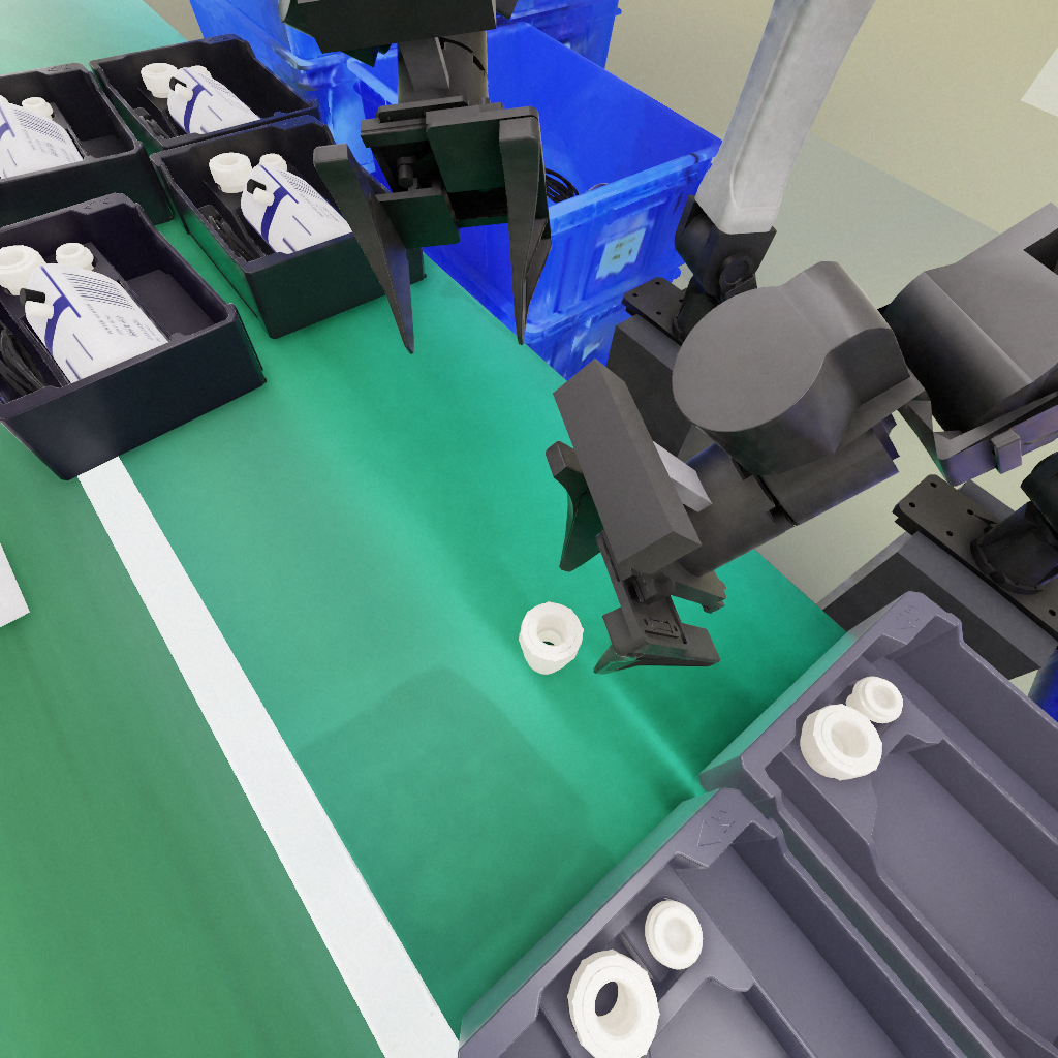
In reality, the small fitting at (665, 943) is 31 mm wide.
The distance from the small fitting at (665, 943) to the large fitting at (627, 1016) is 39 mm.
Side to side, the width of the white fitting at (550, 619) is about 46 mm.
